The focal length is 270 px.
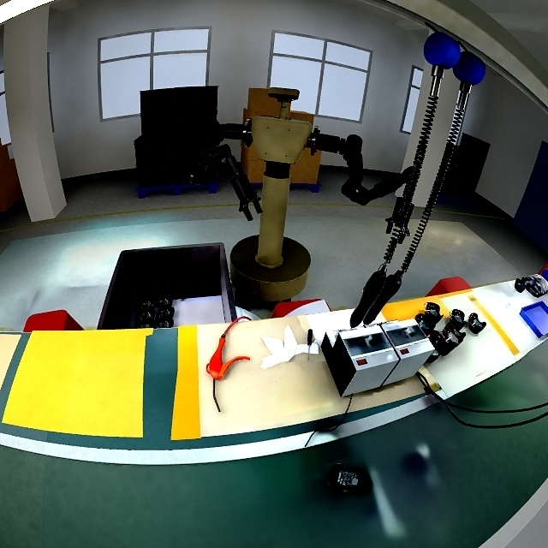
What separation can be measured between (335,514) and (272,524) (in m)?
0.148

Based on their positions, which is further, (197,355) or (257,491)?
(197,355)

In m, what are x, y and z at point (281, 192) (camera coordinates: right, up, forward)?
(0.041, 0.458, 1.493)

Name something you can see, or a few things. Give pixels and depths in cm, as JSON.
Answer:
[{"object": "red air blow gun", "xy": [214, 365], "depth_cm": 73.8}, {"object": "black crate", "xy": [143, 276], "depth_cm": 133.2}, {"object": "screw feeder", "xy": [363, 371], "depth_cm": 63.2}]

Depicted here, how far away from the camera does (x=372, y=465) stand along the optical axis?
560mm

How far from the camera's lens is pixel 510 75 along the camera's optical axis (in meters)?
0.374

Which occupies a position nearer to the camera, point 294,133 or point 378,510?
point 378,510

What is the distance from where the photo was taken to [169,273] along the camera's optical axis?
53.57 inches

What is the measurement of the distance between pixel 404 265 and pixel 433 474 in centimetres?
59.4

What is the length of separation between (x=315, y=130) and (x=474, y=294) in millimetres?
1175

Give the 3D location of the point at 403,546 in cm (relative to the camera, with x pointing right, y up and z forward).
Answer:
(31.0, -65.2, 36.8)

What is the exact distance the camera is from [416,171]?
0.442m

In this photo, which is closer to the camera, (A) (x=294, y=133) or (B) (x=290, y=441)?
(B) (x=290, y=441)

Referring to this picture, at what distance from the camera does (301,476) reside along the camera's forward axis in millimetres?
539

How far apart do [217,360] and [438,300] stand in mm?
974

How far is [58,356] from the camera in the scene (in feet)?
2.256

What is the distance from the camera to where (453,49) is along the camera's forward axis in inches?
10.87

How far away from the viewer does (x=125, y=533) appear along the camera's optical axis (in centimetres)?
35.7
